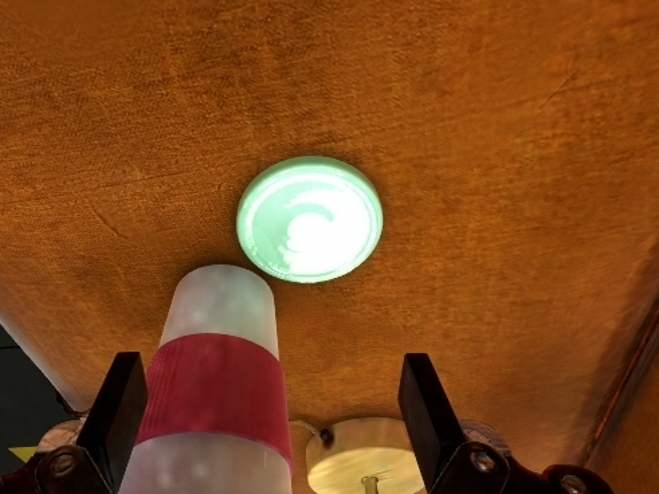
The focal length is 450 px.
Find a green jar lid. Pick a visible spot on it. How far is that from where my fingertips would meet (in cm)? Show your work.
Where the fingertips would meet: at (272, 350), depth ≈ 16.2 cm
Green jar lid: at (310, 236), depth ≈ 26.3 cm
Ahead = object depth − fingertip depth = 26.3 − 16.2 = 10.1 cm
Right of the fingertips ≈ 2.2 cm
Down from the fingertips ≈ -4.9 cm
Straight-line distance = √(ahead² + right² + down²) = √(10.1² + 2.2² + (-4.9)²) = 11.4 cm
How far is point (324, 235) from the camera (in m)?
0.262
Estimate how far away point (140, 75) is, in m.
0.213
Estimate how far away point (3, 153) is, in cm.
24.3
